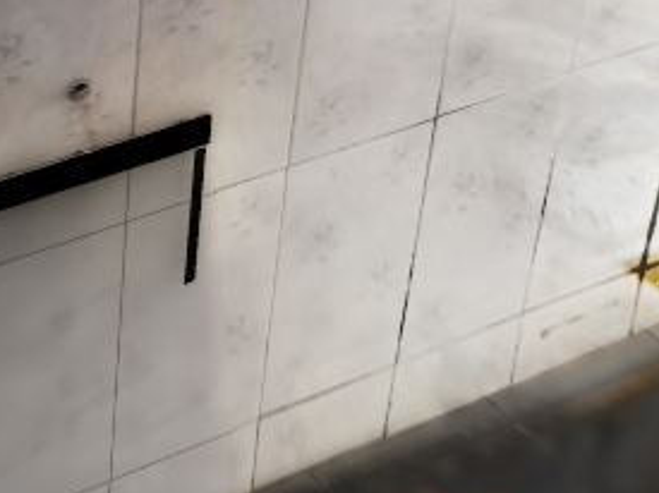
the surface at <257, 204> depth (from camera) (metres): 3.69
the surface at <561, 20> observed depth (metres): 3.93
direct distance the surface at <128, 125>–the surface at <94, 123> (metres): 0.07
the surface at <293, 151> depth (from camera) (metres): 3.68
nearer item, the surface at <128, 125> vs the surface at <427, 202>: surface at <128, 125>
Euclidean distance the surface at <293, 151> to the surface at <257, 204> (metres): 0.11
spatial distance the surface at <427, 202> to the surface at <561, 20> (metres): 0.40
